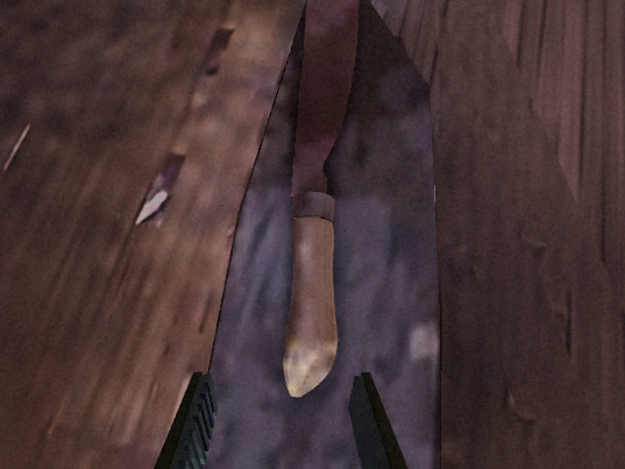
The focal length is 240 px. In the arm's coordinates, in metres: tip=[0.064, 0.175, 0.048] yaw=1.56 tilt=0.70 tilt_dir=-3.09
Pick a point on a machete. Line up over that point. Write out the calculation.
Machete: at (319, 105)
Going straight down, the gripper lands at: (287, 353)
Offset right in the image ~ 0.031 m
Offset up in the image ~ 0.222 m
Image right, in the arm's axes = (cos(yaw), sin(yaw)) = (cos(1.56), sin(1.56)) = (0.011, 1.000)
Image up, in the arm's axes = (-sin(yaw), cos(yaw)) = (-1.000, 0.011)
Move = offset right * image right + offset up * image up = 0.031 * (0.011, 1.000) + 0.222 * (-1.000, 0.011) = (-0.222, 0.033) m
Goal = tip + move = (0.064, 0.175) + (-0.222, 0.033) = (-0.158, 0.208) m
Length of the move = sqrt((-0.222)**2 + 0.033**2) = 0.224 m
Lined up before moving (within 0.02 m)? 0.224 >= 0.02, so no
